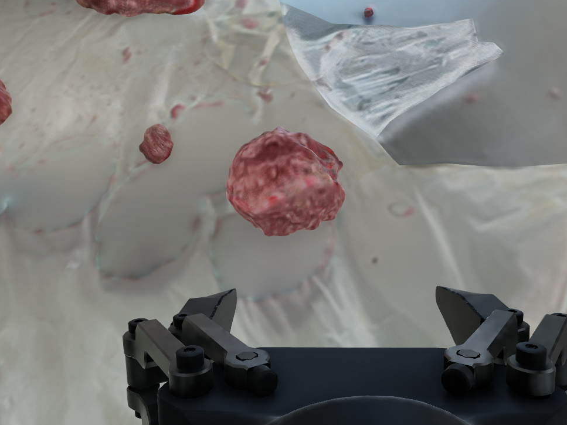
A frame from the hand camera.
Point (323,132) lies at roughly 40.7 cm from the camera.
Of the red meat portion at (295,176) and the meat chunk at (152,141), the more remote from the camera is the meat chunk.
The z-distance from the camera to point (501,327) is 13.6 cm.
